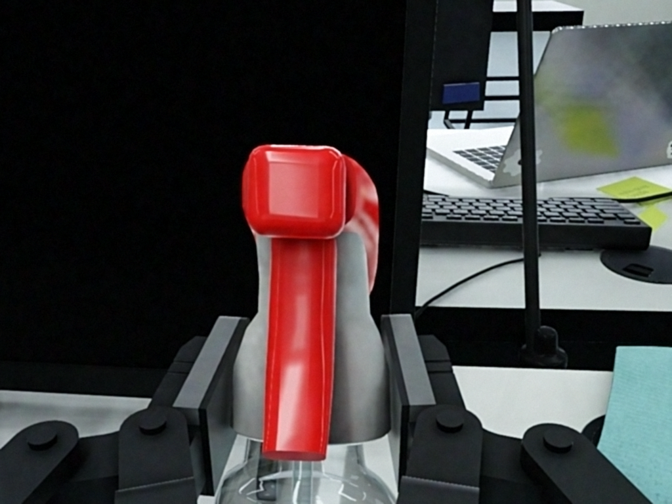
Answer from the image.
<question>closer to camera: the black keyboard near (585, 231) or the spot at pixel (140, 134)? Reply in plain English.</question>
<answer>That would be the spot at pixel (140, 134).</answer>
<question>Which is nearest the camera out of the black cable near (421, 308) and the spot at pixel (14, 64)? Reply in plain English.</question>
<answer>The spot at pixel (14, 64) is nearer.</answer>
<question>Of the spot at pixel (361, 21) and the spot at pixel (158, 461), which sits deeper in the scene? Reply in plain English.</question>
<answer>The more distant is the spot at pixel (361, 21).</answer>
